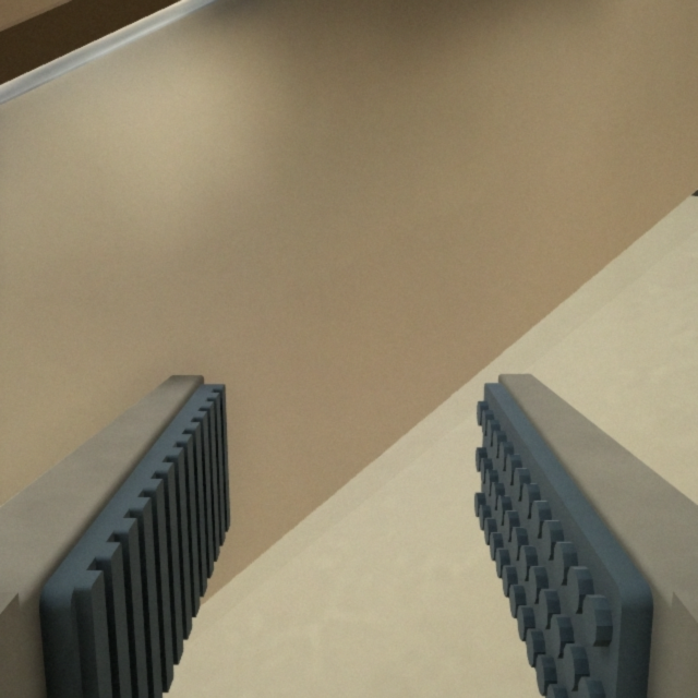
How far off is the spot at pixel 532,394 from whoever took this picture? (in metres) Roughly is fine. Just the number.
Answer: 0.09
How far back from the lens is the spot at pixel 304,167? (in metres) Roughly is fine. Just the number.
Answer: 0.11
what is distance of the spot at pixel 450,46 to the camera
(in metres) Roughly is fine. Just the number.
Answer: 0.12
